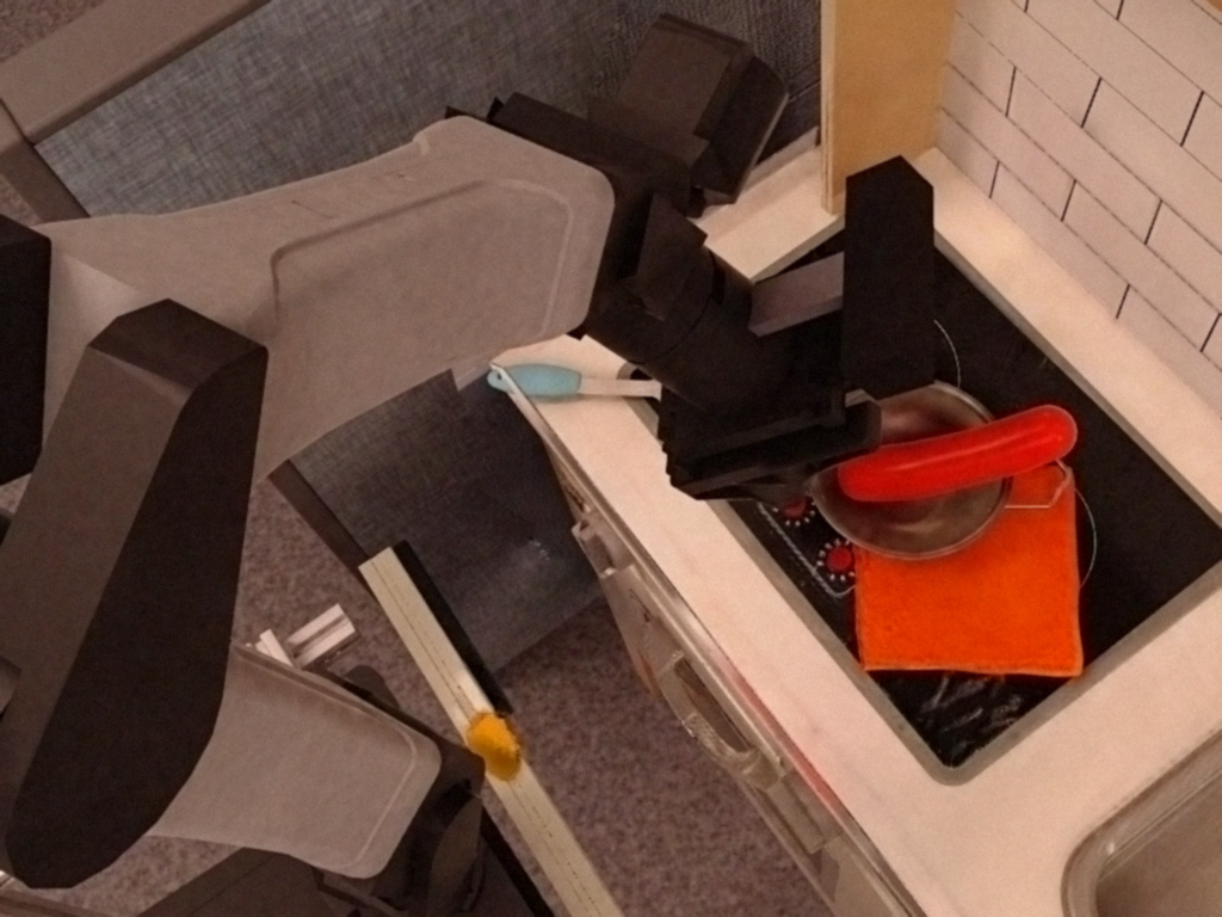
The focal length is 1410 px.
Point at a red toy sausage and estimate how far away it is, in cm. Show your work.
Location: (1041, 445)
Endpoints: (840, 487), (1076, 428)
Size in pixels = √((1076 − 840)² + (487 − 428)²) = 243 px
Physical size ≈ 11.3 cm
Depth = focal length × physical size / size in pixels = 1410 × 11.3 / 243 = 65.6 cm
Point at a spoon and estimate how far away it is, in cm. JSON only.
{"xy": [545, 385], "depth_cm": 76.1}
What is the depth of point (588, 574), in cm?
133.2
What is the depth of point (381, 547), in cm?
104.7
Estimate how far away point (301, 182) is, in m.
0.377
